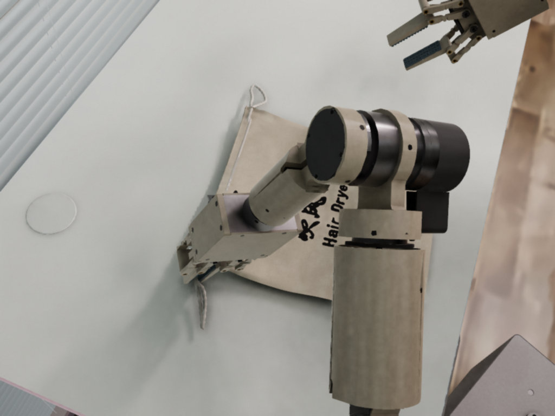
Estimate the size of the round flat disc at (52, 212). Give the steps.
Physical size ≈ 6.2 cm
Edges: (26, 221), (75, 205)
Size in pixels = √((75 − 26)² + (221 − 205)²) = 52 px
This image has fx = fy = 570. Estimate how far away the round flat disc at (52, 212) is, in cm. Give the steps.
Distance = focal length × physical size ÷ size in pixels = 570 × 6.2 ÷ 52 = 68.0 cm
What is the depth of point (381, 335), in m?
0.402
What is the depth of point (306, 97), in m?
0.878
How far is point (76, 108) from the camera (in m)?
0.824
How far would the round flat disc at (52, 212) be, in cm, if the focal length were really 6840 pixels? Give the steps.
Distance = focal length × physical size ÷ size in pixels = 6840 × 6.2 ÷ 52 = 815.5 cm
